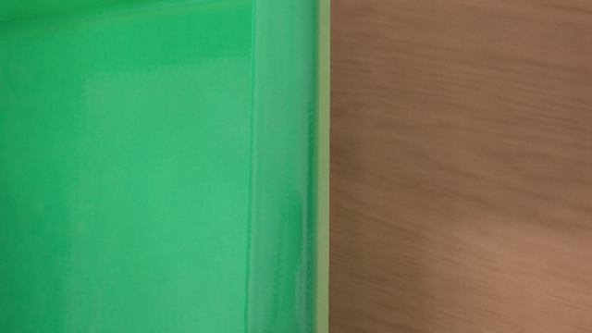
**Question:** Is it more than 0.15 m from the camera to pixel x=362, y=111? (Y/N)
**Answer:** Y.

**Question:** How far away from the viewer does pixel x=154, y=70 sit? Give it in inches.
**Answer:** 10.1 in.

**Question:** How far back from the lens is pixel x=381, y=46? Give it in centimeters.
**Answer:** 25.4 cm.

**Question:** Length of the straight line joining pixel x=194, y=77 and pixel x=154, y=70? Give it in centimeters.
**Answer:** 2.5 cm.

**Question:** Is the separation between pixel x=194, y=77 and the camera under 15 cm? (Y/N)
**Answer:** N.

